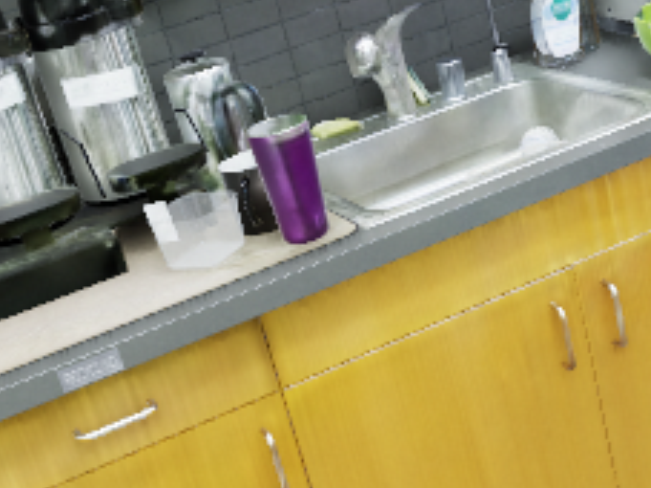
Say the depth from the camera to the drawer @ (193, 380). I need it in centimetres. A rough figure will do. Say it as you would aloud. One hundred seventy-nine centimetres.
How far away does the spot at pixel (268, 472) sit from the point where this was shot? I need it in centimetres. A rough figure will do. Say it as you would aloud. One hundred eighty-six centimetres.
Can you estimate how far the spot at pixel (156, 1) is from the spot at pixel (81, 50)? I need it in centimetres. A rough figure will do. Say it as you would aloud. Thirty-one centimetres.
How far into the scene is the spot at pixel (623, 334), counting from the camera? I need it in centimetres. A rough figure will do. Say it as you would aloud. Two hundred centimetres.
